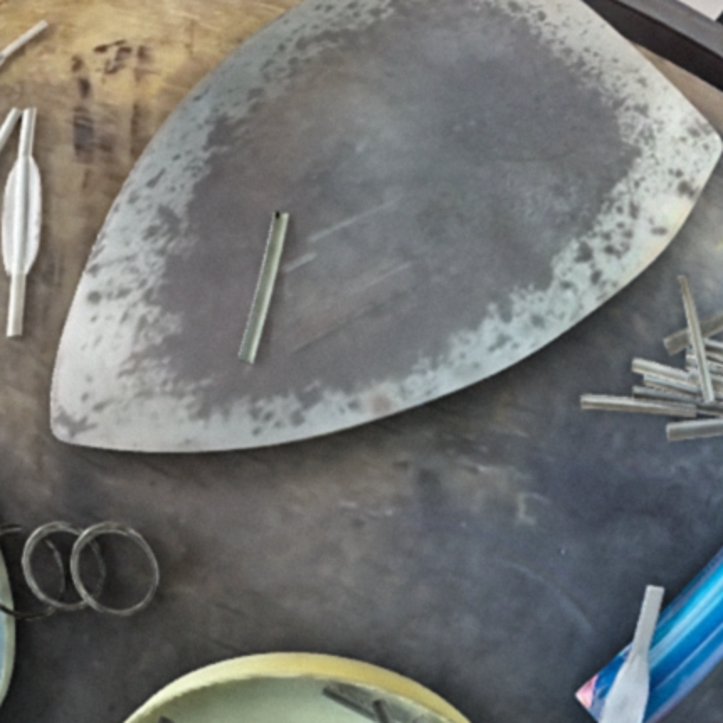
The point at 264,511 is at a depth of 0.13 m.
Along the camera's viewing axis, the grey metal plate located at 474,140 is 0.13 m out.
From the viewpoint of this photo, the point at 453,19 is 0.14 m away.
Looking at the point at 686,64 and the point at 148,239, what sits nearer the lens is the point at 148,239.
